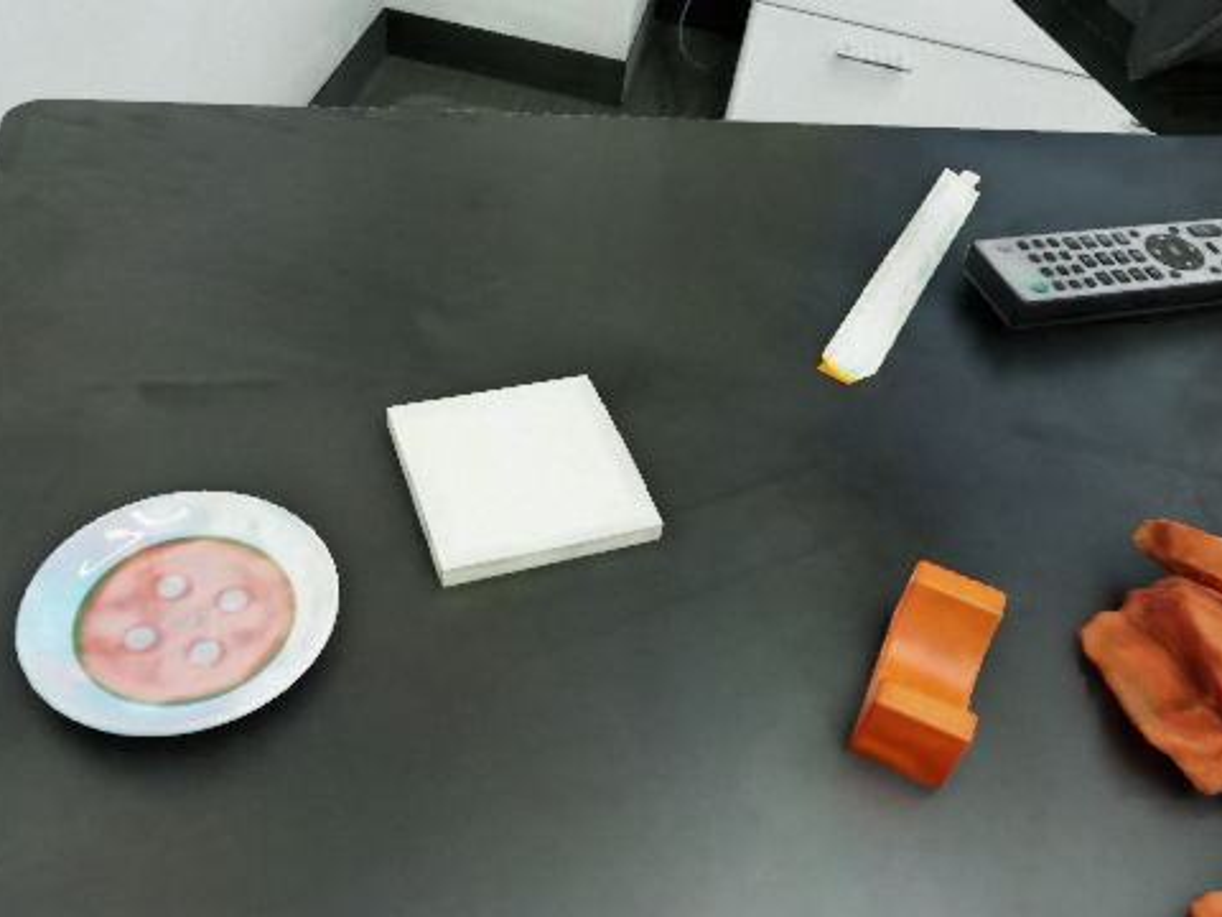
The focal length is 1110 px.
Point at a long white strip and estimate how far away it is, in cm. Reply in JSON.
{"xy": [866, 345], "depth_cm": 48.0}
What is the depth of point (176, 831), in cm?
29.5
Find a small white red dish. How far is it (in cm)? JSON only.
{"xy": [138, 630], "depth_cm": 33.0}
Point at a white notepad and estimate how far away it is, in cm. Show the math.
Position in the image: (540, 457)
Endpoints: (412, 498), (625, 450)
Span in the image = √((625 − 412)² + (498 − 450)²) = 218 px
Actual span ≈ 7.8 cm
Depth = focal length × actual span / span in the image = 1110 × 7.8 / 218 = 39.7 cm
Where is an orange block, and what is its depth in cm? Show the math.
Position in the image: (922, 650)
Endpoints: (900, 773), (965, 578)
Span in the image = √((965 − 900)² + (773 − 578)²) = 206 px
Actual span ≈ 6.6 cm
Depth = focal length × actual span / span in the image = 1110 × 6.6 / 206 = 35.6 cm
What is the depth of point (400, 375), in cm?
42.9
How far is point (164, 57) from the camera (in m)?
1.392
